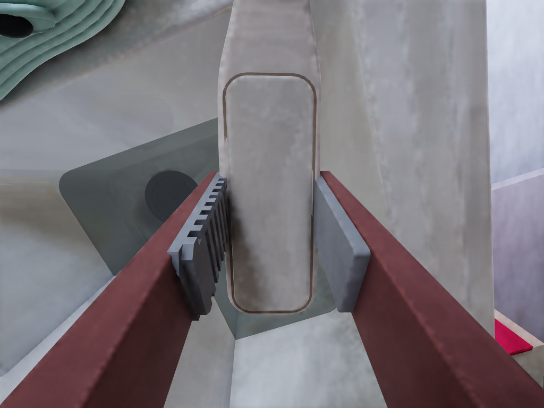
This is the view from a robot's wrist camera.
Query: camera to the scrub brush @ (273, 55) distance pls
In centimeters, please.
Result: 6.0 centimeters
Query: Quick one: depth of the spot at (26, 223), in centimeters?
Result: 25.1 centimeters
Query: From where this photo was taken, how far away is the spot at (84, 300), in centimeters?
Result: 28.7 centimeters
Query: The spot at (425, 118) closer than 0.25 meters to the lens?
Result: Yes
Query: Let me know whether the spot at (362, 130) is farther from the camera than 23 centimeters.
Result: No
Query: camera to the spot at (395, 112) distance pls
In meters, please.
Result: 0.135 meters
